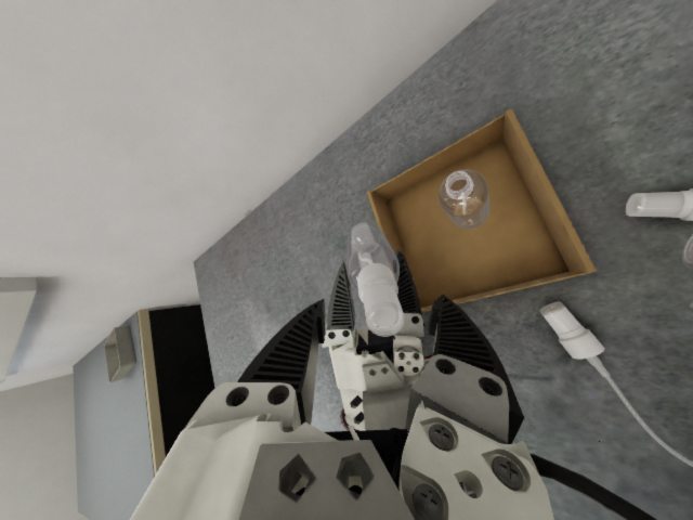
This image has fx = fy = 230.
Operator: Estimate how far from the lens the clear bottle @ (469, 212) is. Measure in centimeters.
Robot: 18.2
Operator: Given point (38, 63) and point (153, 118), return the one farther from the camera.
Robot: point (153, 118)
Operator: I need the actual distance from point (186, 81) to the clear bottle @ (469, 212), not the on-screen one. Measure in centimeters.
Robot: 29.7
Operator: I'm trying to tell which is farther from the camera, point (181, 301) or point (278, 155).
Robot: point (181, 301)
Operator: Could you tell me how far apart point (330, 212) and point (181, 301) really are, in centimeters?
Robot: 86.4
